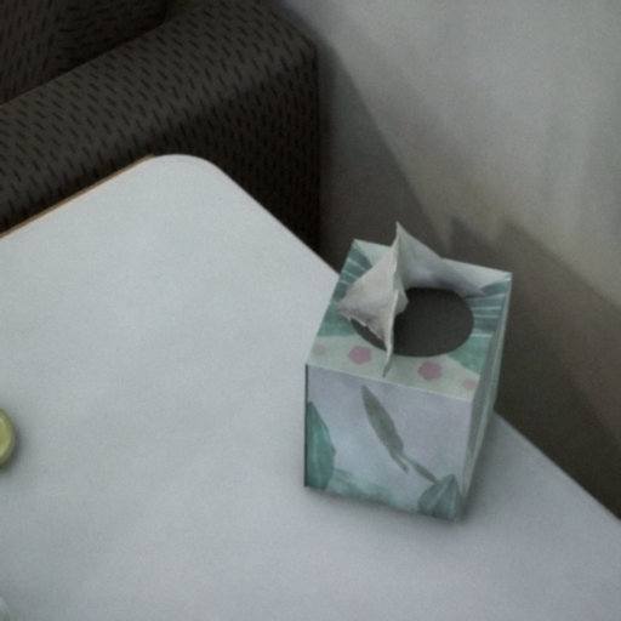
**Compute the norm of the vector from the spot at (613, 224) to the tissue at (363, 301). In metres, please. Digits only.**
0.4

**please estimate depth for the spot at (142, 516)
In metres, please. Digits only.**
1.2

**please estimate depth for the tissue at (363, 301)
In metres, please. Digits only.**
1.2

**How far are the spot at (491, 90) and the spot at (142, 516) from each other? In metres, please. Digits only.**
0.5

